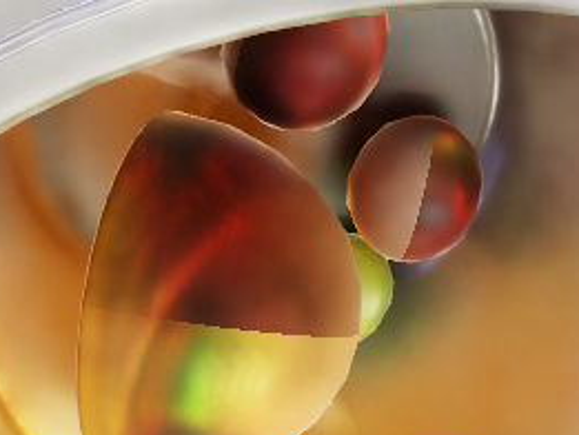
<question>Find the distance between the small reddish-brown fruit near <395, 183> and the camera.</question>
<answer>20.6 cm</answer>
<question>is the small reddish-brown fruit near <395, 183> thinner than 4.7 cm across
Yes or no?</question>
<answer>yes</answer>
